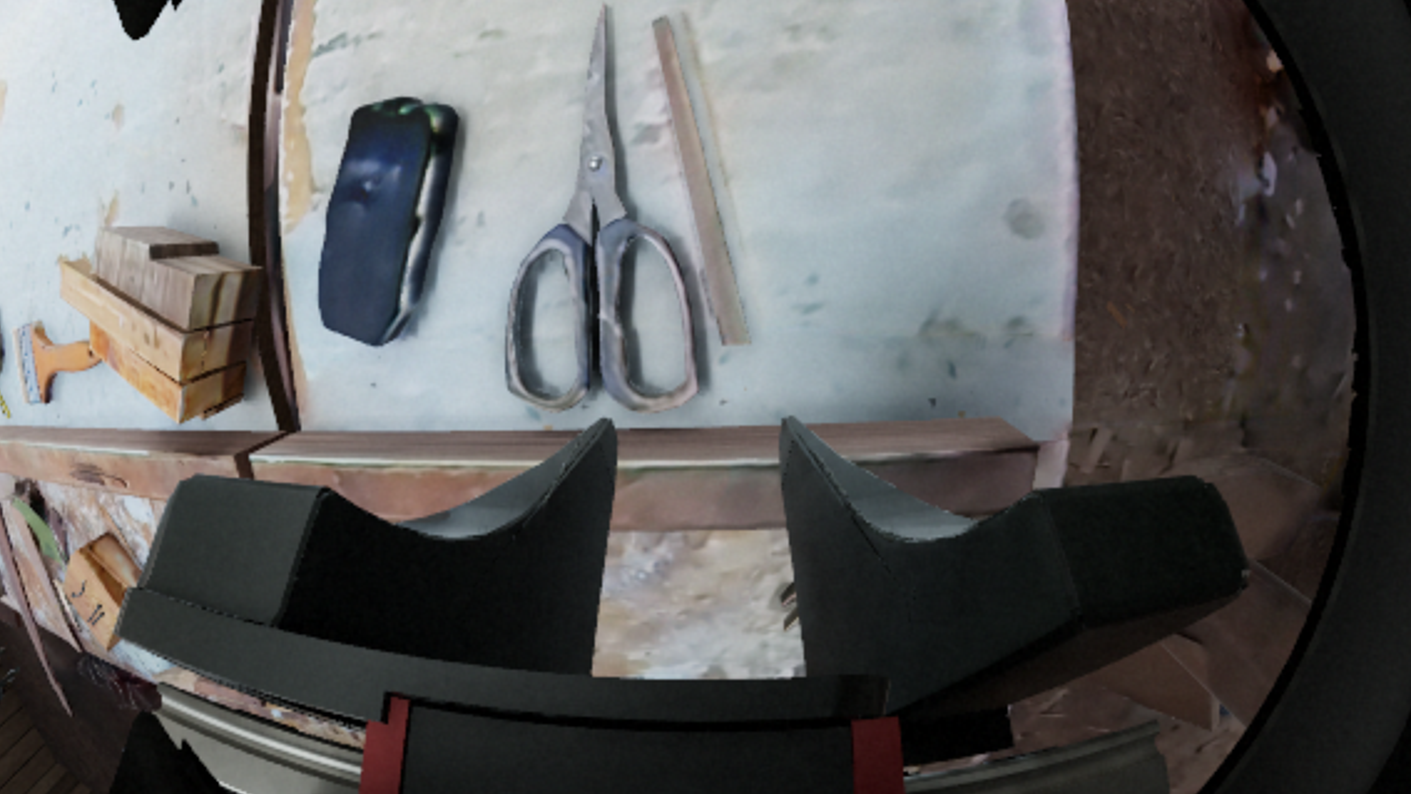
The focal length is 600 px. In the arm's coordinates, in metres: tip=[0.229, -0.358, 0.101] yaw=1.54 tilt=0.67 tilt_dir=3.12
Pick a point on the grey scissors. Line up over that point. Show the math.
Grey scissors: at (608, 250)
Going straight down, the gripper lands at: (705, 335)
Offset right in the image ≈ -0.042 m
Offset up in the image ≈ 0.039 m
Image right, in the arm's axes = (cos(yaw), sin(yaw)) = (cos(1.54), sin(1.54)) = (0.031, 1.000)
Image up, in the arm's axes = (-sin(yaw), cos(yaw)) = (-1.000, 0.031)
Move = offset right · image right + offset up · image up = -0.042 · (0.031, 1.000) + 0.039 · (-1.000, 0.031) = (-0.040, -0.041) m
Target = tip + move = (0.229, -0.358) + (-0.040, -0.041) = (0.189, -0.399) m
Length of the move = √((-0.040)² + (-0.041)²) = 0.057 m
Lined up before the move (within 0.02 m)? 0.057 ≥ 0.02, so no
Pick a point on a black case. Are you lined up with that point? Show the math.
Black case: at (384, 255)
Going straight down, the gripper lands at: (705, 335)
Offset right in the image ≈ -0.149 m
Offset up in the image ≈ 0.042 m
Image right, in the arm's axes = (cos(yaw), sin(yaw)) = (cos(1.54), sin(1.54)) = (0.031, 1.000)
Image up, in the arm's axes = (-sin(yaw), cos(yaw)) = (-1.000, 0.031)
Move = offset right · image right + offset up · image up = -0.149 · (0.031, 1.000) + 0.042 · (-1.000, 0.031) = (-0.047, -0.148) m
Target = tip + move = (0.229, -0.358) + (-0.047, -0.148) = (0.182, -0.506) m
Length of the move = √((-0.047)² + (-0.148)²) = 0.155 m
Lined up (within 0.02 m)? 0.155 ≥ 0.02, so no
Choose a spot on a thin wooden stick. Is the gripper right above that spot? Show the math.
Thin wooden stick: at (688, 123)
Going straight down, the gripper lands at: (705, 335)
Offset right in the image ≈ -0.008 m
Offset up in the image ≈ 0.097 m
Image right, in the arm's axes = (cos(yaw), sin(yaw)) = (cos(1.54), sin(1.54)) = (0.031, 1.000)
Image up, in the arm's axes = (-sin(yaw), cos(yaw)) = (-1.000, 0.031)
Move = offset right · image right + offset up · image up = -0.008 · (0.031, 1.000) + 0.097 · (-1.000, 0.031) = (-0.097, -0.005) m
Target = tip + move = (0.229, -0.358) + (-0.097, -0.005) = (0.132, -0.363) m
Length of the move = √((-0.097)² + (-0.005)²) = 0.097 m
Lined up (within 0.02 m)? 0.097 ≥ 0.02, so no
